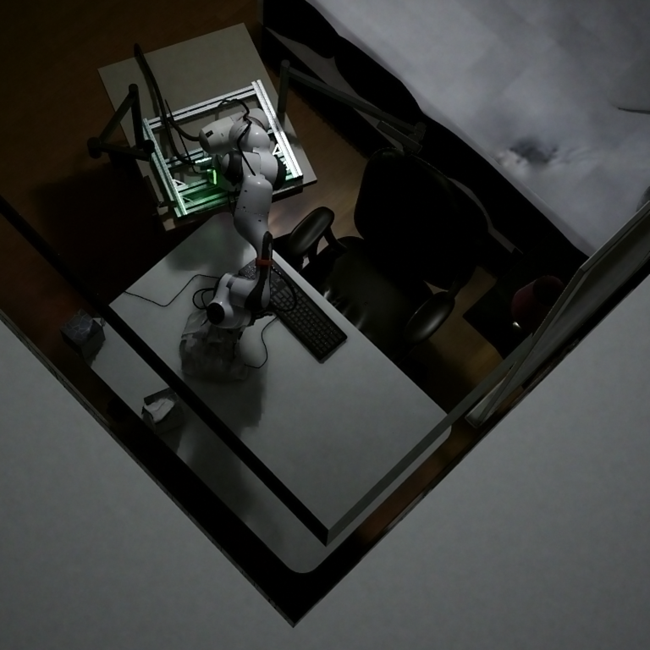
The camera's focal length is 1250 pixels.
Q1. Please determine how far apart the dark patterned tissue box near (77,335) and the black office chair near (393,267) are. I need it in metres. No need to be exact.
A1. about 1.3 m

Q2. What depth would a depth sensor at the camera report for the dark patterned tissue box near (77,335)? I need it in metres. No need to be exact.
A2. about 4.3 m

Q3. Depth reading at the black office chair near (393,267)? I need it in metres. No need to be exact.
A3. about 5.0 m

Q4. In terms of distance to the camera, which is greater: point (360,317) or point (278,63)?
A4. point (278,63)

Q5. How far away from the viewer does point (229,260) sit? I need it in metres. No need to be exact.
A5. about 4.6 m

